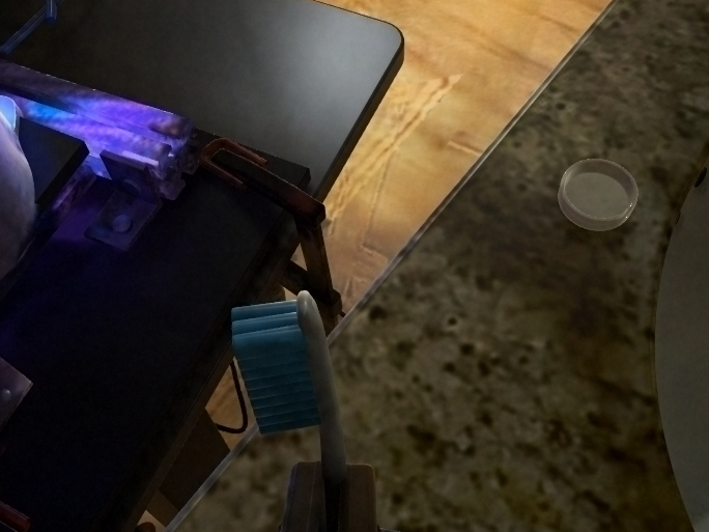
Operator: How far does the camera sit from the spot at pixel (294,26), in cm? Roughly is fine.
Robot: About 62 cm from the camera.
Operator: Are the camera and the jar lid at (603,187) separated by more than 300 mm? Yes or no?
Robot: yes
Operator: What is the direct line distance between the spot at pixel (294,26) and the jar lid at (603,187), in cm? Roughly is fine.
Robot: They're about 32 cm apart.
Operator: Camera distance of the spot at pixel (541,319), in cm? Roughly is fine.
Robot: Roughly 36 cm.
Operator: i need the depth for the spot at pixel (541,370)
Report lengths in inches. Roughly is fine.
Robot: The spot at pixel (541,370) sits about 14 in away.
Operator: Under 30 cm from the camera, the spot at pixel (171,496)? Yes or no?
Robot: no
